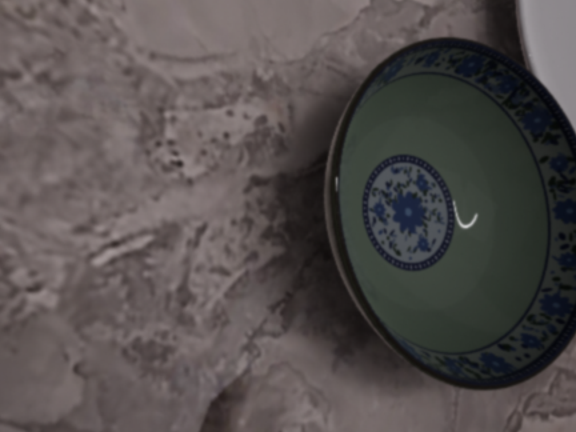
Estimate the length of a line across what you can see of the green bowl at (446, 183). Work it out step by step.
Physical size ≈ 15.3 cm
Edge pixels: (406, 46), (519, 383)
Apparent size = √((519 − 406)² + (383 − 46)²) = 355 px
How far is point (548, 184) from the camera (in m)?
0.319
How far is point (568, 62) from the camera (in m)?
0.389
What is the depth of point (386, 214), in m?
0.313
